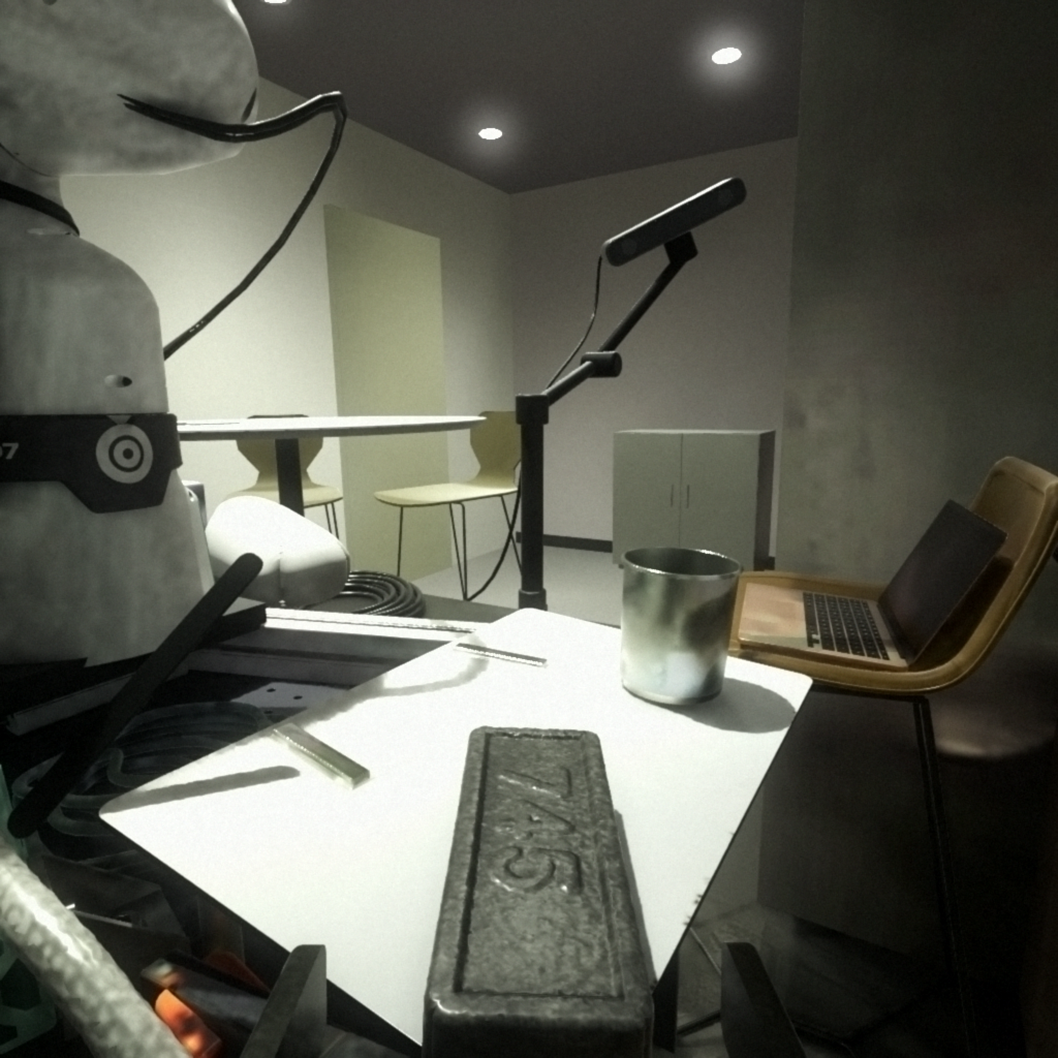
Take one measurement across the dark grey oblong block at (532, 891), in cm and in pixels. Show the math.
Physical span ≈ 4.9 cm
Edges: (443, 891), (629, 891)
Apparent span = 629 − 443 = 186 px
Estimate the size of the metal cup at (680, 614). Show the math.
Physical span ≈ 9.0 cm
Edges: (679, 704), (682, 547)
Apparent span = √((682 − 679)² + (704 − 547)²) = 157 px
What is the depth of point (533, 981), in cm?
15.0
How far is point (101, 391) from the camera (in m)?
0.376
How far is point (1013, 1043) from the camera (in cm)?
114.7
